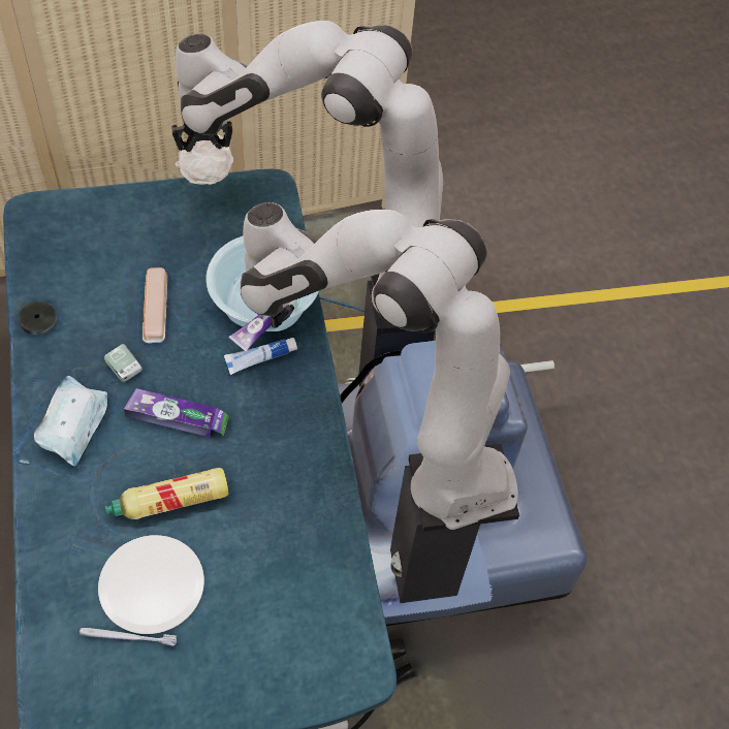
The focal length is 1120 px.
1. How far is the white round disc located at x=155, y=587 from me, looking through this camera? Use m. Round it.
2.2m
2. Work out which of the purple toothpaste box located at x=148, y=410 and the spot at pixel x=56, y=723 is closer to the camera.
the spot at pixel x=56, y=723
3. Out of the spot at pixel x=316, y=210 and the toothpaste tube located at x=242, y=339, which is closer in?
the toothpaste tube located at x=242, y=339
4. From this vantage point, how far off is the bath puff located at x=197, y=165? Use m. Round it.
2.6m
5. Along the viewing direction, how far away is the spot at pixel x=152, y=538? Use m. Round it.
2.3m
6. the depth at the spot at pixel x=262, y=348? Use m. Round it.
2.5m
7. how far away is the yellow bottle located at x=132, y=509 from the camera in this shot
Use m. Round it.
2.2m
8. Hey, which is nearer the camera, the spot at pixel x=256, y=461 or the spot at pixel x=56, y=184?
the spot at pixel x=256, y=461
